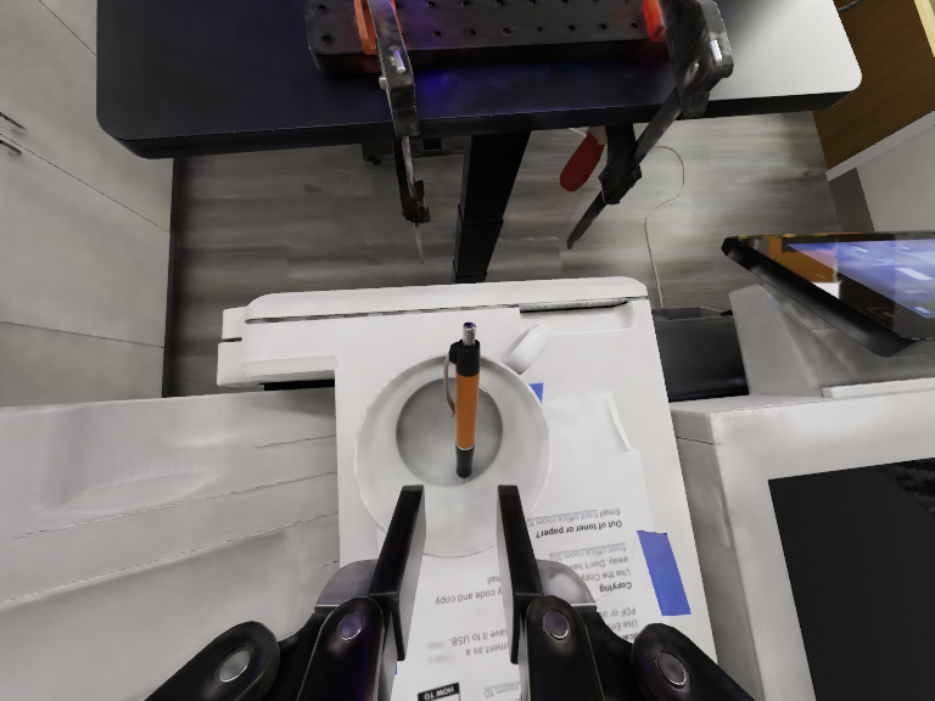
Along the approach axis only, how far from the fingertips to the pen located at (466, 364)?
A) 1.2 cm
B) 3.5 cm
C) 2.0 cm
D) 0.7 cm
B) 3.5 cm
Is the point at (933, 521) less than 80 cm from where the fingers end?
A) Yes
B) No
A) Yes
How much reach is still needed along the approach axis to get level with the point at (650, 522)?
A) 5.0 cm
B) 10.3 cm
B) 10.3 cm
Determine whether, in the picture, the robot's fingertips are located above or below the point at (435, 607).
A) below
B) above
B) above
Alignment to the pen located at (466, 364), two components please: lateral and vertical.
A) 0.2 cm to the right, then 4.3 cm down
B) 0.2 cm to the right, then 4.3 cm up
B) 0.2 cm to the right, then 4.3 cm up
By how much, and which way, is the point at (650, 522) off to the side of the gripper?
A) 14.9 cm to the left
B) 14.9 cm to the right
B) 14.9 cm to the right
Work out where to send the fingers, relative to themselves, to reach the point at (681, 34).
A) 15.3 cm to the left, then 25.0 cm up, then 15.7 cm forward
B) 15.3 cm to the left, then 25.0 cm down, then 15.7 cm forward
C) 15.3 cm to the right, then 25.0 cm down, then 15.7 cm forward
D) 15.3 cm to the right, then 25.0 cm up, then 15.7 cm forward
D) 15.3 cm to the right, then 25.0 cm up, then 15.7 cm forward
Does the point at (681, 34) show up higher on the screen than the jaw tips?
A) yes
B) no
A) yes
